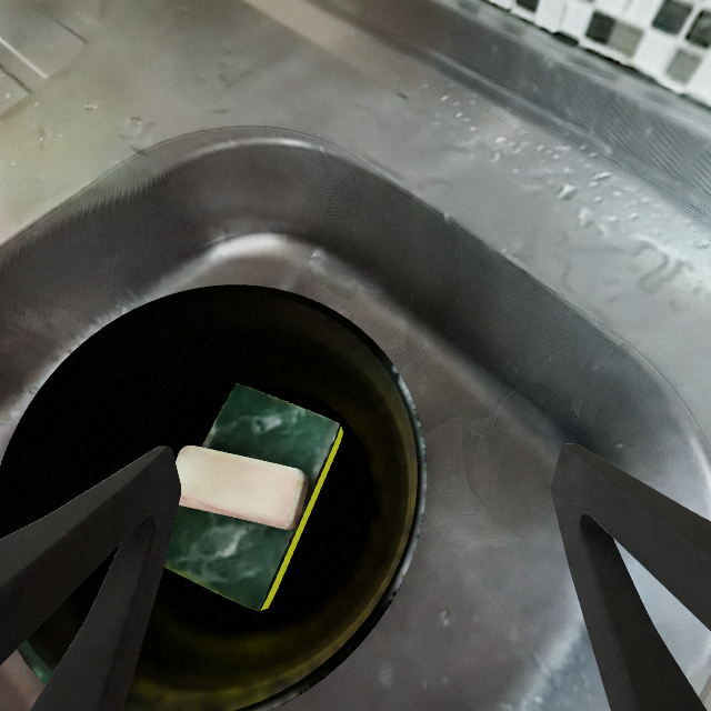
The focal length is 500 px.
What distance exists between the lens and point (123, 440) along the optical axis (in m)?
0.308

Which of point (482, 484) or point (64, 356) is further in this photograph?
point (64, 356)

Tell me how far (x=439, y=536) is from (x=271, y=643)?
11.3 centimetres

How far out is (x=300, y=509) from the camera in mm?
278

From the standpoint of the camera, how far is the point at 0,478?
238mm

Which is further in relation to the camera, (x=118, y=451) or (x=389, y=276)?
(x=389, y=276)

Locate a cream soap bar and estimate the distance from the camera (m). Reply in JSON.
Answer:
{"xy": [237, 494], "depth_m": 0.270}

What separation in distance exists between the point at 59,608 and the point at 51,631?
0.017 m

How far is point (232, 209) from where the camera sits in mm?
375

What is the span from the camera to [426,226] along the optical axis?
0.977 feet

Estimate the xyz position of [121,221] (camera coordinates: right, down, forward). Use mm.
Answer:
(-157, -90, 333)

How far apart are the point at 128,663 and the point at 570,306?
0.788 feet

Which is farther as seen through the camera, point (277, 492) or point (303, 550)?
point (303, 550)

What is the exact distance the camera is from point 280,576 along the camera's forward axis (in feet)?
0.939

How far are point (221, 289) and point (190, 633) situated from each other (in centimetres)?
19.1

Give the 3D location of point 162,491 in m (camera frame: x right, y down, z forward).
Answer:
(-0.041, 0.029, 0.105)

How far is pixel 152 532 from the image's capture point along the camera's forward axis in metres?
0.101

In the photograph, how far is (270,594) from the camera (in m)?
0.278
